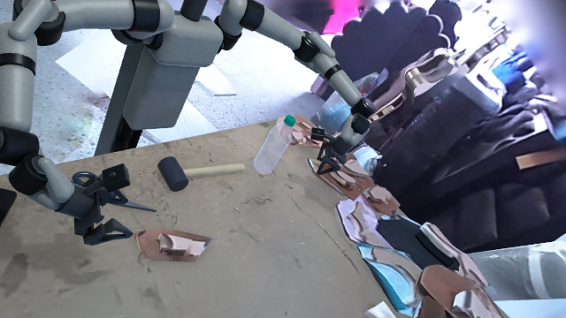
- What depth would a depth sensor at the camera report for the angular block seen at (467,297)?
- approx. 1.23 metres
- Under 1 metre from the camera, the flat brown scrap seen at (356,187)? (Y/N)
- N
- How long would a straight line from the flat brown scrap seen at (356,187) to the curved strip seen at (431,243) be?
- approx. 0.40 metres
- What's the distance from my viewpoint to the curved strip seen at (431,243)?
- approx. 1.47 metres
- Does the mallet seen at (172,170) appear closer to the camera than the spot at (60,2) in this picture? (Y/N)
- N
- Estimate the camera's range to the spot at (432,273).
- approx. 1.28 metres
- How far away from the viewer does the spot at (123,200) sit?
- approx. 0.83 metres
